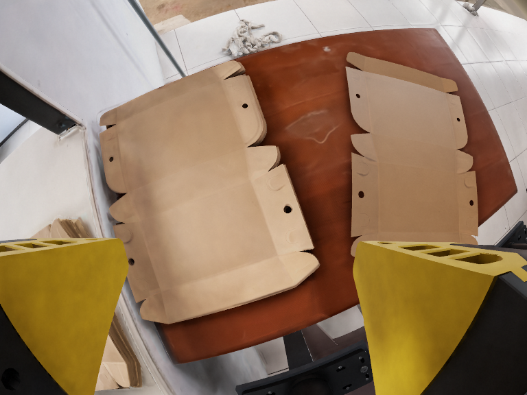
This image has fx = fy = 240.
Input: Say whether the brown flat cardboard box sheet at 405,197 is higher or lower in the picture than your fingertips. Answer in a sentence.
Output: In the picture, the brown flat cardboard box sheet at 405,197 appears higher than the fingertips.
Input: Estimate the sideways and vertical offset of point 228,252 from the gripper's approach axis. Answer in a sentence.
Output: Aligning the claw with point 228,252 in the gripper's frame takes 0.038 m to the left and 0.126 m down.
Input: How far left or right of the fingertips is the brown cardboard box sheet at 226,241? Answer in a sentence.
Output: To line the gripper up with the brown cardboard box sheet at 226,241, it needs to move 0.040 m to the left.
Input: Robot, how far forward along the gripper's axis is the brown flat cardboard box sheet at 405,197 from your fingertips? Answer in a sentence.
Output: Measured along the approach axis, the fingertips are short of the brown flat cardboard box sheet at 405,197 by 0.250 m.
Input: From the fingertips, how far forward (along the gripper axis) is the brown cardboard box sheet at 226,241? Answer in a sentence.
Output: Depth-wise, along the approach, the brown cardboard box sheet at 226,241 lies in front of the fingers by 0.214 m.
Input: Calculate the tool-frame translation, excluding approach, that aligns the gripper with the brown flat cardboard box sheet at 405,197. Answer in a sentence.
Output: Aligning the claw with the brown flat cardboard box sheet at 405,197 in the gripper's frame takes 0.235 m to the right and 0.061 m down.
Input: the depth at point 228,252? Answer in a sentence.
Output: The picture puts point 228,252 at a depth of 0.321 m.
